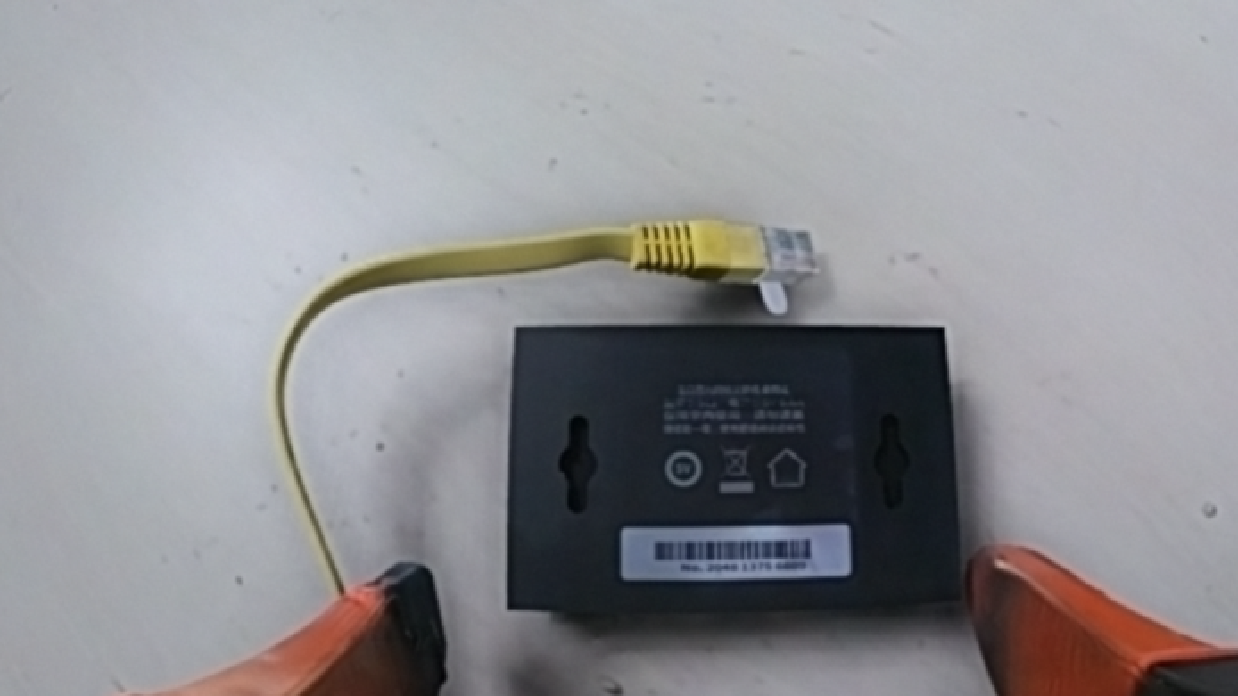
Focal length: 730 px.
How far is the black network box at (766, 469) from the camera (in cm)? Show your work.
True size ≈ 8.2 cm
Opposite edges: (508, 469), (955, 469)
Apparent size = 955 − 508 = 447 px
Depth = focal length × true size / apparent size = 730 × 8.2 / 447 = 13.4 cm
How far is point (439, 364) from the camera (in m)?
0.15
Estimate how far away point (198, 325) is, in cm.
15.4
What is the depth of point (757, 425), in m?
0.13
